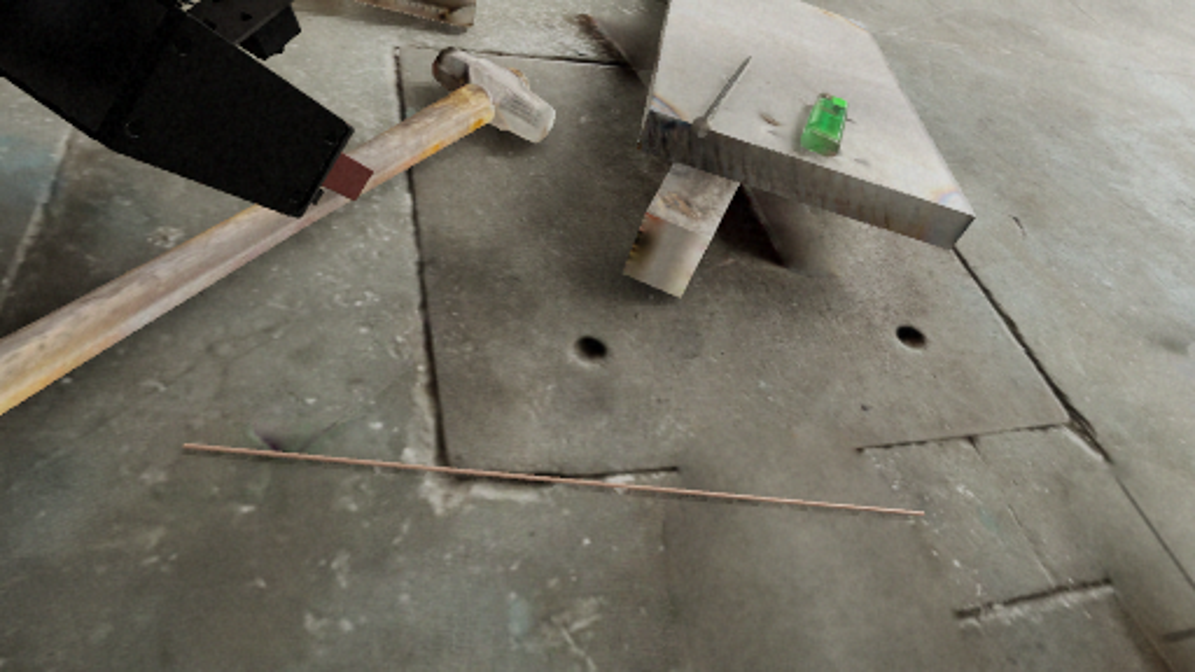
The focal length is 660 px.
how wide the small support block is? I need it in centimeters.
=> 3.8 cm
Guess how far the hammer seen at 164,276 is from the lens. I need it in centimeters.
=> 29.3 cm
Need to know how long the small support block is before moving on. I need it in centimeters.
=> 7.4 cm
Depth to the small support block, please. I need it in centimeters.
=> 36.3 cm
